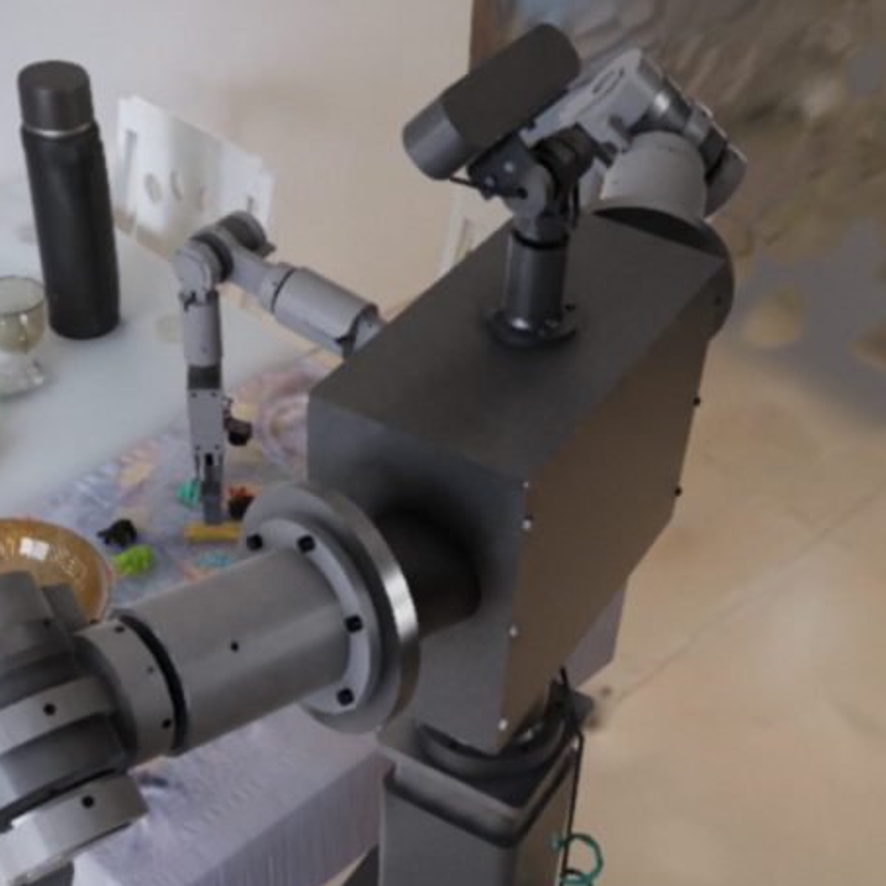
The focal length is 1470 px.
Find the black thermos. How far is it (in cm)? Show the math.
Pixel: (85, 288)
Edge pixels: (35, 233), (113, 222)
Span in the image = √((113 - 35)² + (233 - 222)²) = 79 px
Actual span ≈ 11.2 cm
Depth = focal length · actual span / span in the image = 1470 · 11.2 / 79 = 208.4 cm
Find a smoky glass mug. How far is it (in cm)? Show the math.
Pixel: (6, 323)
Edge pixels: (9, 276), (9, 354)
Span in the image = 354 - 276 = 78 px
Actual span ≈ 12.2 cm
Depth = focal length · actual span / span in the image = 1470 · 12.2 / 78 = 229.9 cm
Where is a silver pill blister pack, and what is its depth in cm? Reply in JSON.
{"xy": [18, 376], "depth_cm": 213.9}
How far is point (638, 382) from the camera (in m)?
1.03
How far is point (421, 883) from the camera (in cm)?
138.8
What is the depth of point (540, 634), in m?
1.05
